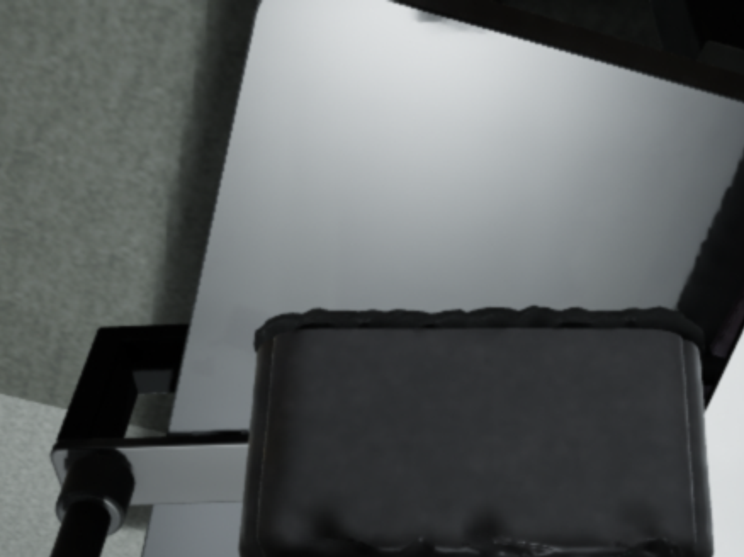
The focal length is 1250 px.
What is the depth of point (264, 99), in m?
0.34
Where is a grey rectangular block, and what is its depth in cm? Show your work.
Pixel: (476, 486)
Endpoints: (242, 492), (710, 492)
Size in pixels = 710 - 242 = 468 px
Real size ~ 4.9 cm
Depth = focal length * real size / size in pixels = 1250 * 4.9 / 468 = 13.1 cm
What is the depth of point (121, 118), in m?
1.42
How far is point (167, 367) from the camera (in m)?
0.47
